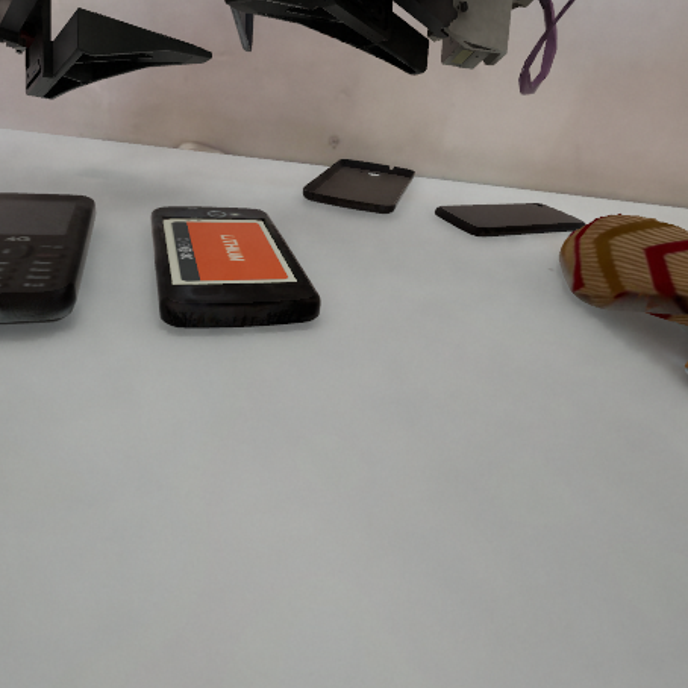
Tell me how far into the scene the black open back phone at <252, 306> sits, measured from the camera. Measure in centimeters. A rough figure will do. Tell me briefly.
22 cm, roughly.
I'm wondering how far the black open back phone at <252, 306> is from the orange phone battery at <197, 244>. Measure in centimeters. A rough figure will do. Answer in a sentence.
The distance is about 7 cm.
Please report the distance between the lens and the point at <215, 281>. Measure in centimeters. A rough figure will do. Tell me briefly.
Maybe 24 cm.
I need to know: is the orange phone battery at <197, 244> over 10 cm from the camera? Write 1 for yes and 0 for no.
1
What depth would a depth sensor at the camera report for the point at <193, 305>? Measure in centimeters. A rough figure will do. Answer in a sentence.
The depth is 21 cm.
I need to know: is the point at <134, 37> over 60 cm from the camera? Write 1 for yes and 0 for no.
0
